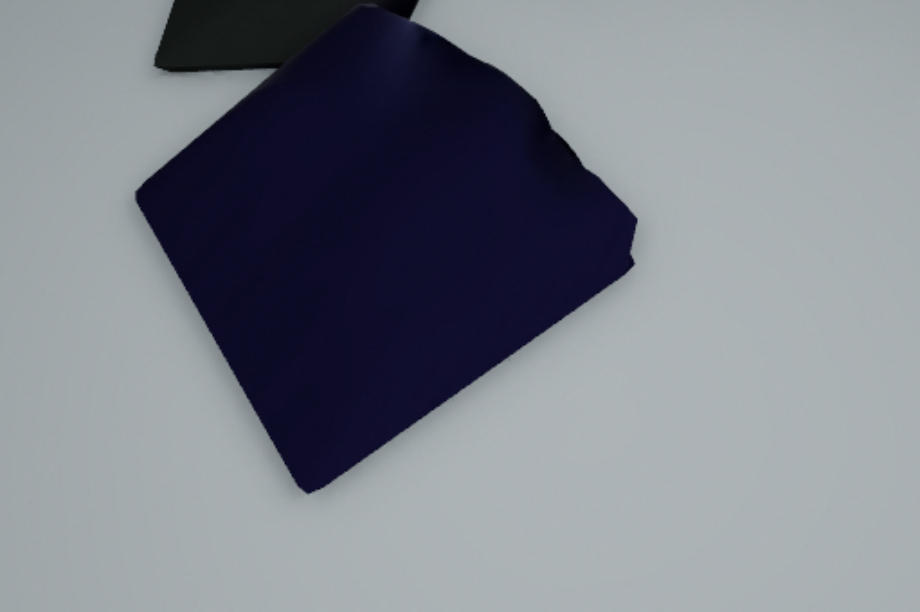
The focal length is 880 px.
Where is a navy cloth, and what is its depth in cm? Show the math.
Position in the image: (429, 180)
Edges: (212, 336), (539, 105)
Span in pixels = sqrt((539 - 212)^2 + (336 - 105)^2) = 400 px
Actual span ≈ 17.3 cm
Distance from the camera = focal length * actual span / span in pixels = 880 * 17.3 / 400 = 38.1 cm
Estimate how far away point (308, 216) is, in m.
0.373
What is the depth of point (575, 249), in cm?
36.4
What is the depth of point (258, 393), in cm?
35.5
